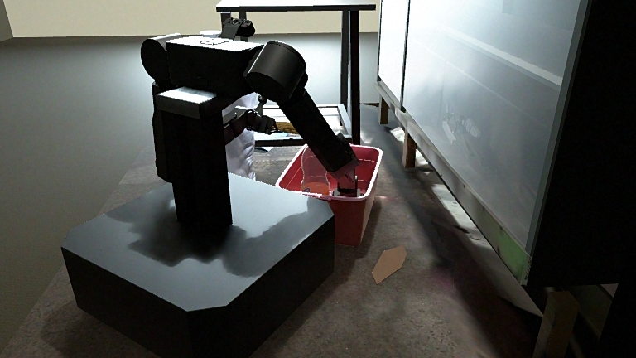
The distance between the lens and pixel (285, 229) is 137 cm.
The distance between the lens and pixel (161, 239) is 132 cm.
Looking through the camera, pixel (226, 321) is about 109 cm away.
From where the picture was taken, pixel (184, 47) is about 125 cm away.
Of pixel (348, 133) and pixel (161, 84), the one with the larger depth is pixel (348, 133).
